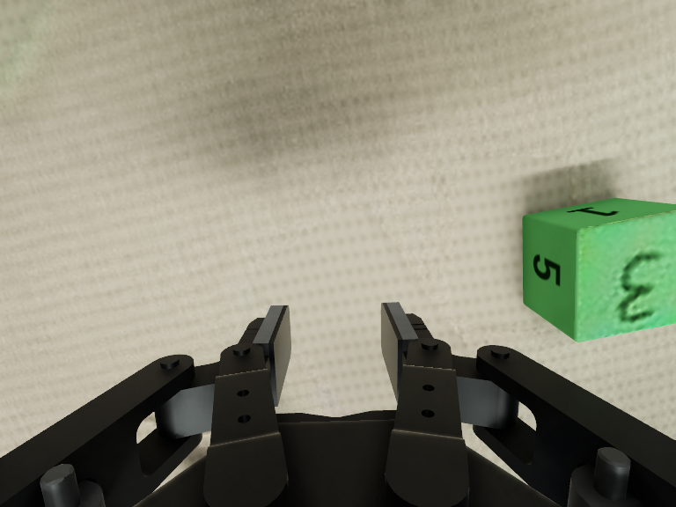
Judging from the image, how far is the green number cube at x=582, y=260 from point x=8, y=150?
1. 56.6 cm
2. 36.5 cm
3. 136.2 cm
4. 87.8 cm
2
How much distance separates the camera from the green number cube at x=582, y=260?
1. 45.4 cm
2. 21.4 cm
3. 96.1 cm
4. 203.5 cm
2
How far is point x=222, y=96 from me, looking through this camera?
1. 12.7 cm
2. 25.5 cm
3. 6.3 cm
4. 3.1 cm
2
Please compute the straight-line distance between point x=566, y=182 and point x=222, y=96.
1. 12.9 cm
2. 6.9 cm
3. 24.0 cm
3
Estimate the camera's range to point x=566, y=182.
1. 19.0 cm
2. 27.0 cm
2
